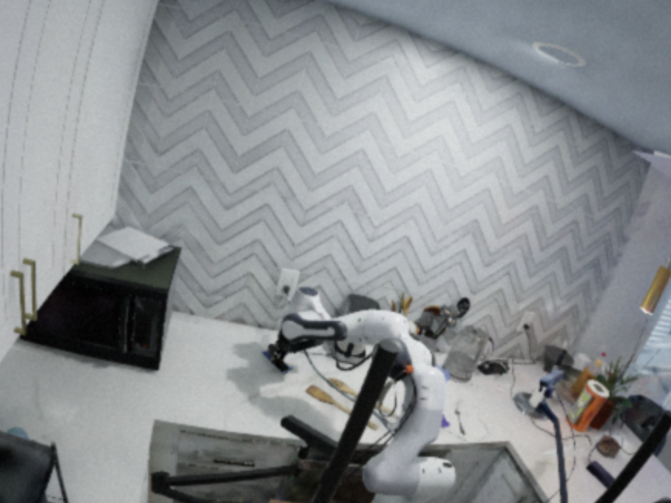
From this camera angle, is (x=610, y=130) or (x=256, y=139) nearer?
(x=256, y=139)

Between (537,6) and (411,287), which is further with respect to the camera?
(411,287)

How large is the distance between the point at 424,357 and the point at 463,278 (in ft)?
2.89

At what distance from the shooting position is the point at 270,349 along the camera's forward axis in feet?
4.94

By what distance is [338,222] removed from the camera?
1689mm

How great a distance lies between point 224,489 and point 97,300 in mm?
814

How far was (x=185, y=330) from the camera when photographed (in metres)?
1.61

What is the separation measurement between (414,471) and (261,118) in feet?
4.08

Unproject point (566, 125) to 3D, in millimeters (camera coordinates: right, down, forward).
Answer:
(1073, -573, 1710)

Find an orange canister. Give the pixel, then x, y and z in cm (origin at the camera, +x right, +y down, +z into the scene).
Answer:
(582, 415), at (114.8, 77.0, 165.3)

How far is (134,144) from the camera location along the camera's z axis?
1.41 m

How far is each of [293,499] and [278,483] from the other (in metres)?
0.11

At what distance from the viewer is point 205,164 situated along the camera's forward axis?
58.99 inches

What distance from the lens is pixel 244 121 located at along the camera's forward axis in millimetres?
1463

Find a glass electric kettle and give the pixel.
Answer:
[469,341]

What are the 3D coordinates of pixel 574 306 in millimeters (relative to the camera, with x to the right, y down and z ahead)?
(1366, 320, 2160)

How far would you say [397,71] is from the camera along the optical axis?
4.891 feet

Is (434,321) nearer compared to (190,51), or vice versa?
(190,51)

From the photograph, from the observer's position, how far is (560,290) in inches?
82.11
